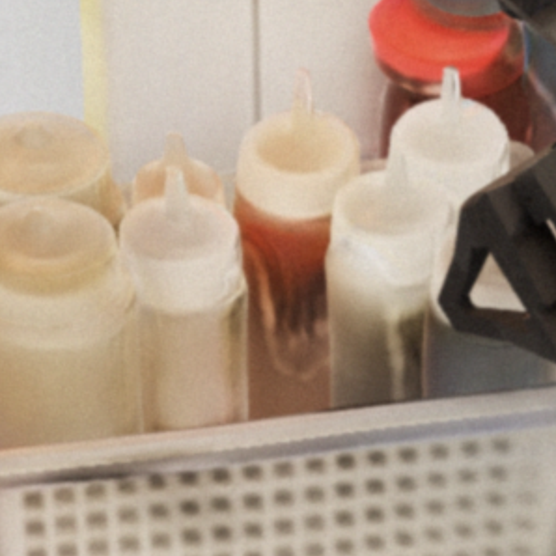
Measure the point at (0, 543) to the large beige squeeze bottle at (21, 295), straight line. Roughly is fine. 10 centimeters.
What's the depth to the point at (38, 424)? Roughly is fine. 114 centimeters.
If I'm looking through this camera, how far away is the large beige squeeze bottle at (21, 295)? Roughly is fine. 112 centimeters.
